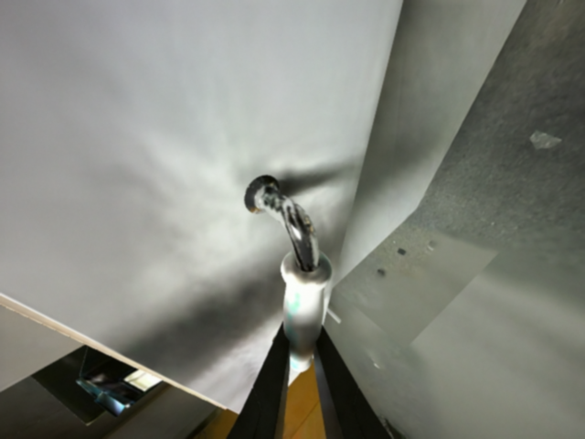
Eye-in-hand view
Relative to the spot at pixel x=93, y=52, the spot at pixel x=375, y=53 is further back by 0.038 m.
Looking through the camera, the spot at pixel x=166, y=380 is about 0.149 m away.
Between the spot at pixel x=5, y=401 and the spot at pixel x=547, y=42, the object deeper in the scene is the spot at pixel x=5, y=401.
